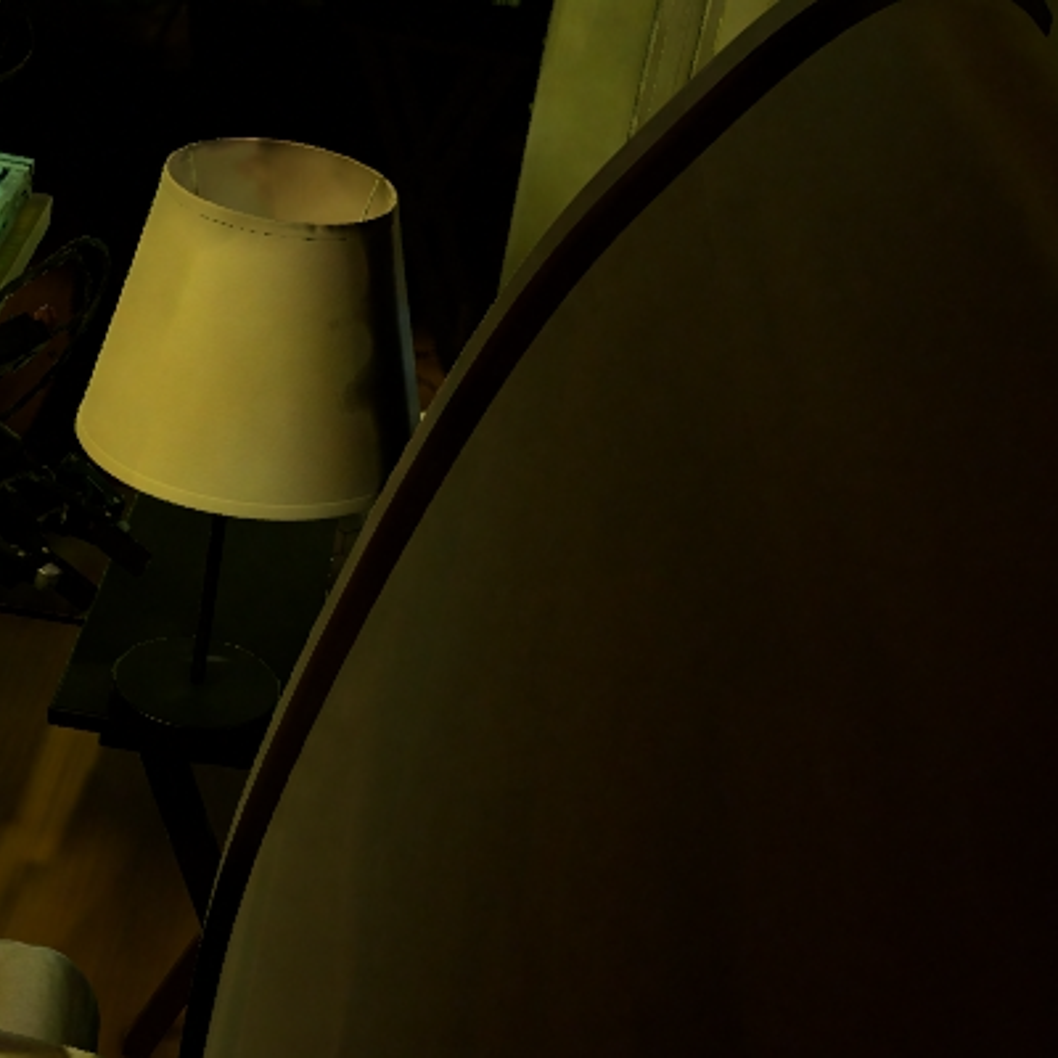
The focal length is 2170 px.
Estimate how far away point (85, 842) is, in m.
2.452
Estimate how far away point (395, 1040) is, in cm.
79.2
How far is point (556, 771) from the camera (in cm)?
77.6
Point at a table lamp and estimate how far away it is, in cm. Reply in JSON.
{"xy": [263, 257], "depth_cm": 125.3}
